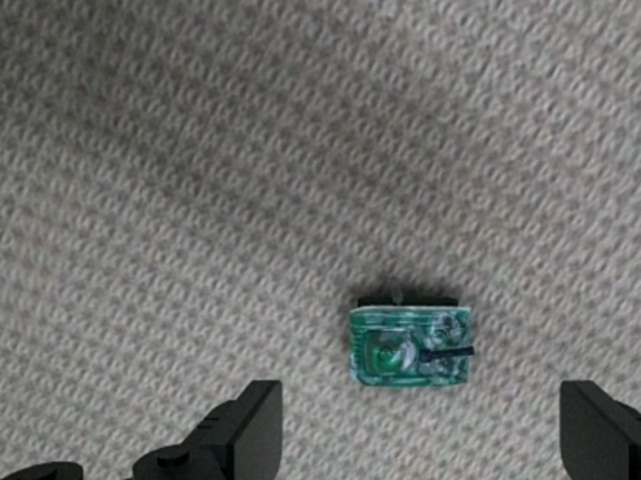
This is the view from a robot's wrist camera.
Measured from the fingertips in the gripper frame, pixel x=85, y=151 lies 133 mm left, 76 mm up and 78 mm forward.
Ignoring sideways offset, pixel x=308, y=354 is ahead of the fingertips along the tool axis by 100 mm.
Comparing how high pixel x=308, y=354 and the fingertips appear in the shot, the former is higher.
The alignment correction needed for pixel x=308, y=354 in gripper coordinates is 46 mm left and 14 mm down.
